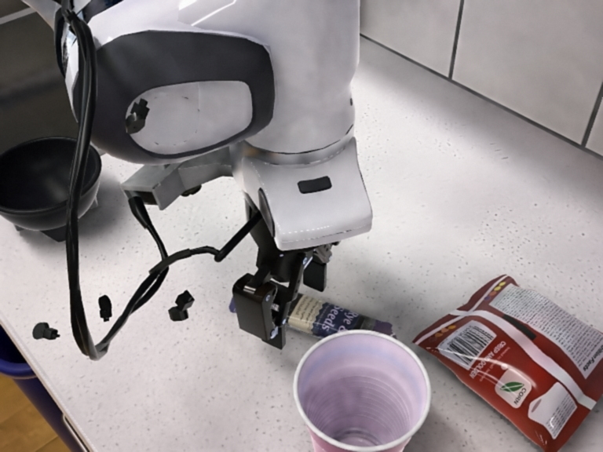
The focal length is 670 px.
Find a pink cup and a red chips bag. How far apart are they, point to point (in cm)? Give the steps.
Pink cup: pixel (334, 400), depth ≈ 51.8 cm
Red chips bag: pixel (537, 377), depth ≈ 52.9 cm
Gap across the image ≈ 16.2 cm
Depth gap = 52.9 - 51.8 = 1.1 cm
Distance = √(gap across the image² + depth gap²) = √(16.2² + 1.1²) = 16.2 cm
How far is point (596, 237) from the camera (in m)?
0.70
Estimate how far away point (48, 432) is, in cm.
149.0
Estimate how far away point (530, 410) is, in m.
0.53
